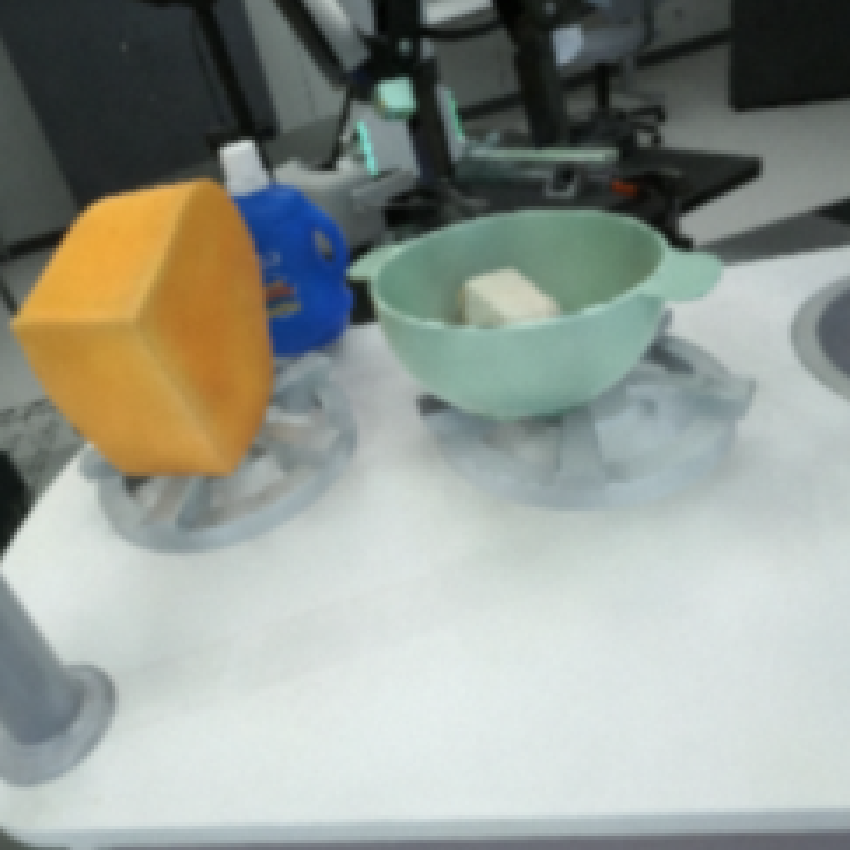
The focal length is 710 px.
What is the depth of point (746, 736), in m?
0.193
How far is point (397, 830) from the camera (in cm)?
19.8
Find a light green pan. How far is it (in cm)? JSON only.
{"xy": [589, 334], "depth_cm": 24.4}
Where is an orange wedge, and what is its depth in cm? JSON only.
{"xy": [176, 390], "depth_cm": 26.6}
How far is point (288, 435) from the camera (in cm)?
32.2
